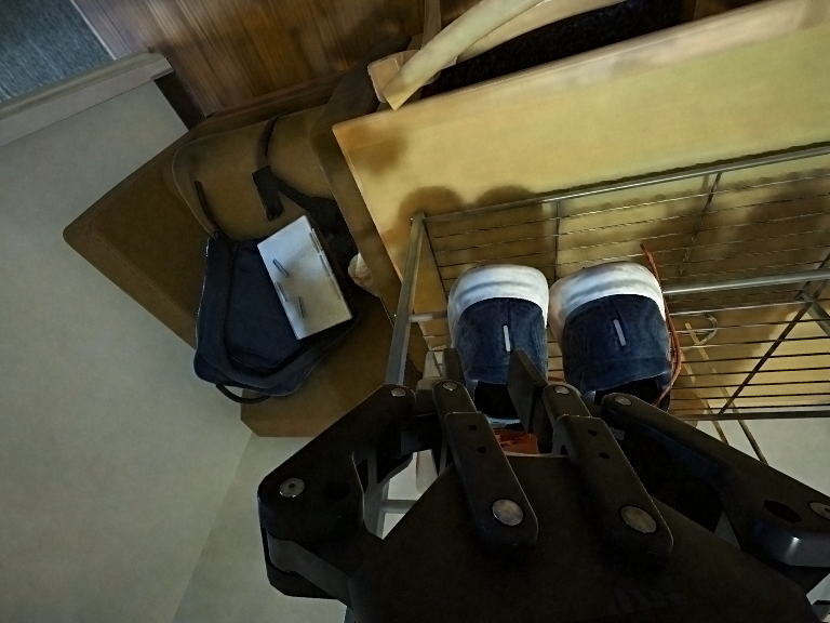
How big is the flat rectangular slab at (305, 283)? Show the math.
Physical size ≈ 29.7 cm
Edges: (281, 229), (325, 328)
Size in pixels = √((325 - 281)² + (328 - 229)²) = 108 px
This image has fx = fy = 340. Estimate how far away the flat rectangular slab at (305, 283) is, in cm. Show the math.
Distance = focal length × physical size / size in pixels = 340 × 29.7 / 108 = 93.5 cm
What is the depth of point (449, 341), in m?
0.706
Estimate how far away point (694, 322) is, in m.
0.666
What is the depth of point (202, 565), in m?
0.993
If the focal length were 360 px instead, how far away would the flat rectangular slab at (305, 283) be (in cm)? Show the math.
Distance = focal length × physical size / size in pixels = 360 × 29.7 / 108 = 99.0 cm
